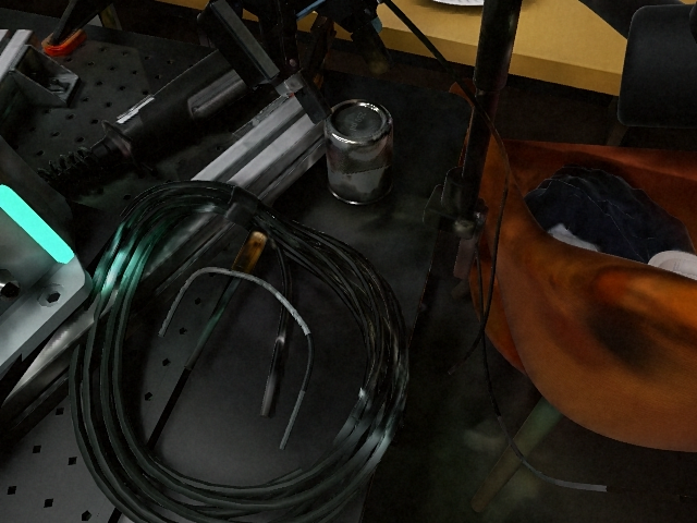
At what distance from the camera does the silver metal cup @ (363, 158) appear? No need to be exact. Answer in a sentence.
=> From the look of it, the silver metal cup @ (363, 158) is 43 cm from the camera.
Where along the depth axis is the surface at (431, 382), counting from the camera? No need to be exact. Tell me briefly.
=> The depth of the surface at (431, 382) is 116 cm.
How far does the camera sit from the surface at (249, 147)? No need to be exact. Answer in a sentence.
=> The z-distance from the camera to the surface at (249, 147) is 44 cm.
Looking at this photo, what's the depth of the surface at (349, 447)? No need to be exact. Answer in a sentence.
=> The distance between the camera and the surface at (349, 447) comes out to 34 cm.
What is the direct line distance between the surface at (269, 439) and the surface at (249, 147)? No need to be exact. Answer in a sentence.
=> The distance from the surface at (269, 439) to the surface at (249, 147) is 22 cm.
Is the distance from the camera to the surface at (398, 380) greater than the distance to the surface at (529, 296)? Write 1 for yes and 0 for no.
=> 0
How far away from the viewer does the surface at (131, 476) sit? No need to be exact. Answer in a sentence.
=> The surface at (131, 476) has a depth from the camera of 33 cm.
